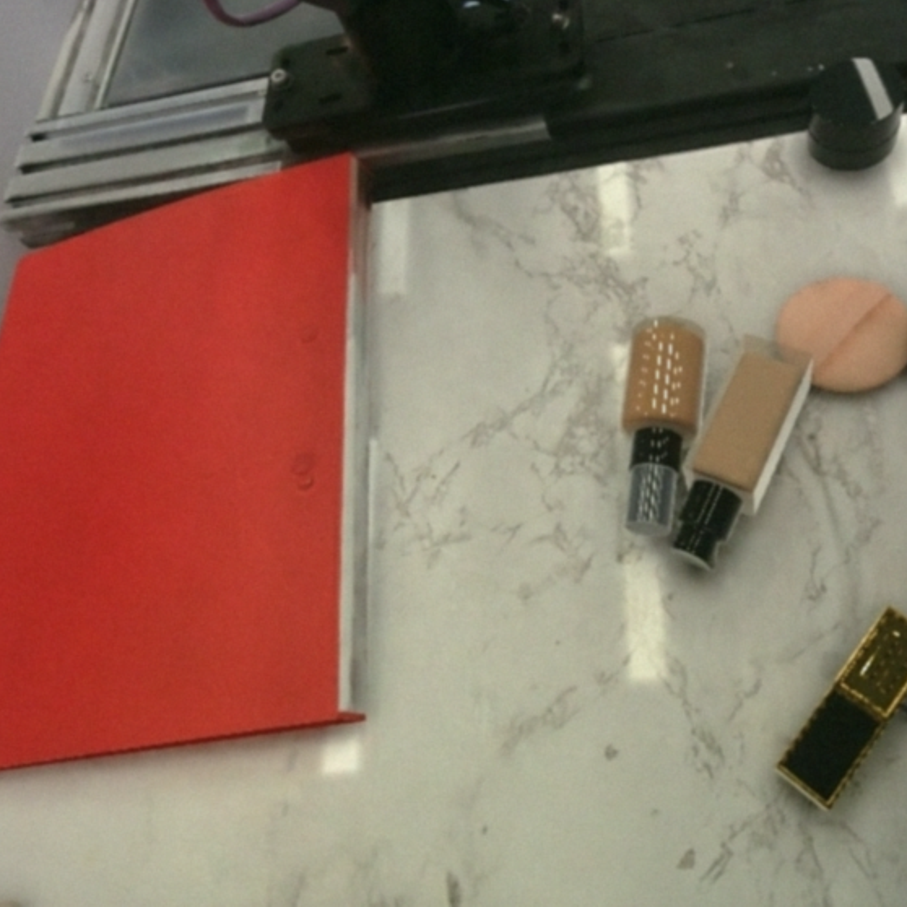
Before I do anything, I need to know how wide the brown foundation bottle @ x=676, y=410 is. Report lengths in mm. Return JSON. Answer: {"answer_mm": 36}
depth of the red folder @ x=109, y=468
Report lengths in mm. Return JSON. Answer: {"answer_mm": 423}
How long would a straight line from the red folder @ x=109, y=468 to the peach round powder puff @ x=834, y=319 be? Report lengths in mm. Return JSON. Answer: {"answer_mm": 375}
